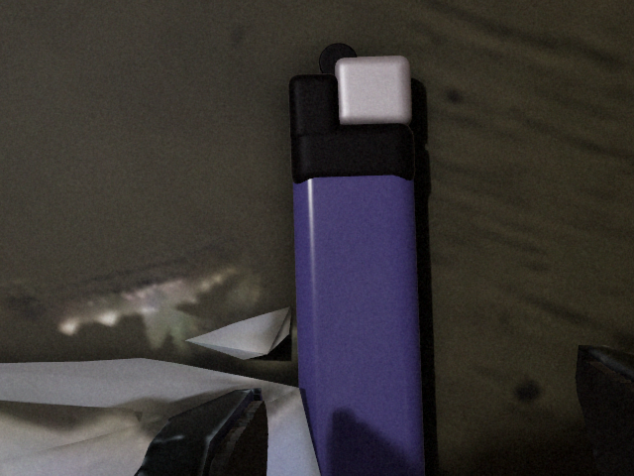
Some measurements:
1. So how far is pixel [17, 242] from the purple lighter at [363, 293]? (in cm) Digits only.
6.7
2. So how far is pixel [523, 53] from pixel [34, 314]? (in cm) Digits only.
10.6
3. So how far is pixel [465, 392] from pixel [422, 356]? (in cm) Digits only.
1.0
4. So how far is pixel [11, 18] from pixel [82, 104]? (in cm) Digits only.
2.2
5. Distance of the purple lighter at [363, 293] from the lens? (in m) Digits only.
0.133
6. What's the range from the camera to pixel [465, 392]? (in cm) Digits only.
14.3
